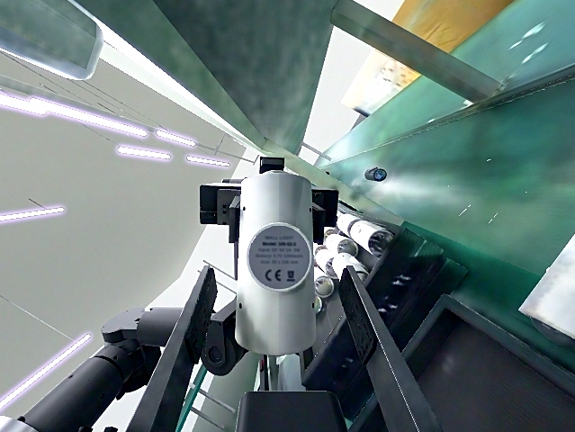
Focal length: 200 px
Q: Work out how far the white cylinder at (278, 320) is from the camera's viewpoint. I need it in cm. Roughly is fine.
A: 11 cm from the camera.
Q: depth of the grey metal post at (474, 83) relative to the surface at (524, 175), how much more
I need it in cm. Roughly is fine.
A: Just about 15 cm.
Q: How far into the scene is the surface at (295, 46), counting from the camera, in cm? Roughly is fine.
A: Its depth is about 36 cm.
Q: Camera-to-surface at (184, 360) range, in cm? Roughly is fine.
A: Somewhere near 9 cm.
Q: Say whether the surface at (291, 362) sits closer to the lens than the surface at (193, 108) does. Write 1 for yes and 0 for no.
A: 0
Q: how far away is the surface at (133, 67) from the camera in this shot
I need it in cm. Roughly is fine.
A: 48 cm.
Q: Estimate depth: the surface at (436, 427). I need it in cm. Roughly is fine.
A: Maybe 8 cm.
